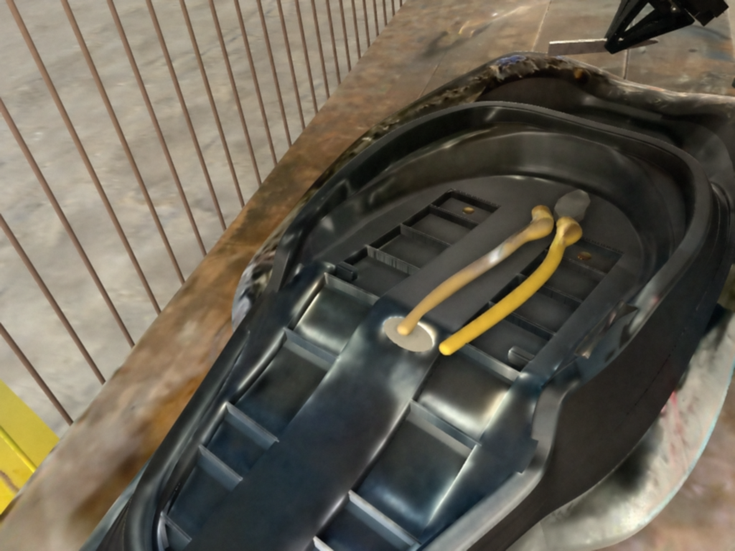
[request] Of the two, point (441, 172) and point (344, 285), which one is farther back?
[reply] point (441, 172)
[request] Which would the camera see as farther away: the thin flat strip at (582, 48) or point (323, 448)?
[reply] thin flat strip at (582, 48)
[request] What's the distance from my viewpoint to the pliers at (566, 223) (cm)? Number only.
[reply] 59.0
